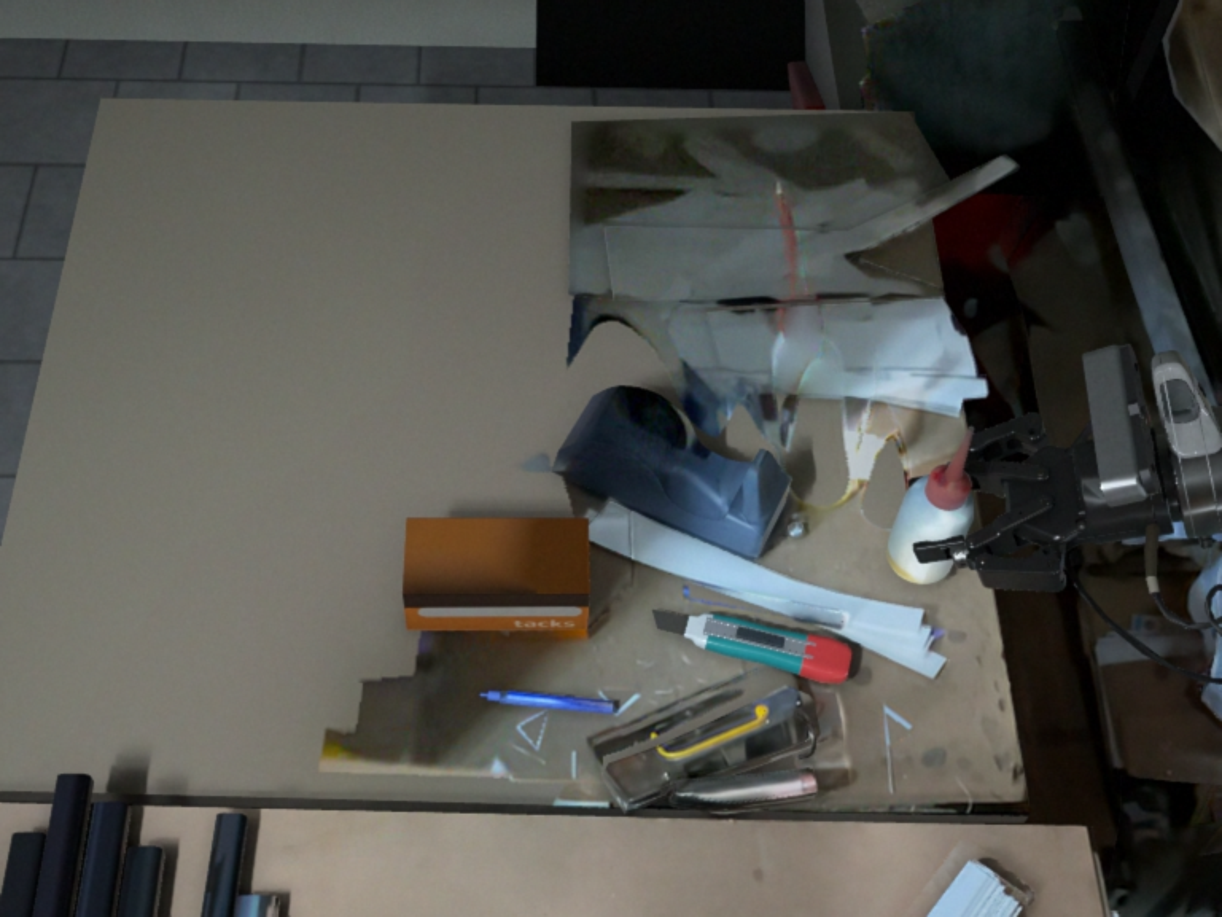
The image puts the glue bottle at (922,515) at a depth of 112.1 cm.
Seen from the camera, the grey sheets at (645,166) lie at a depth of 142.8 cm.
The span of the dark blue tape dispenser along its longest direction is 17.5 cm.
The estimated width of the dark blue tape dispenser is 7.6 cm.
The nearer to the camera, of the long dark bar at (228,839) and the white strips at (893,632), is the long dark bar.
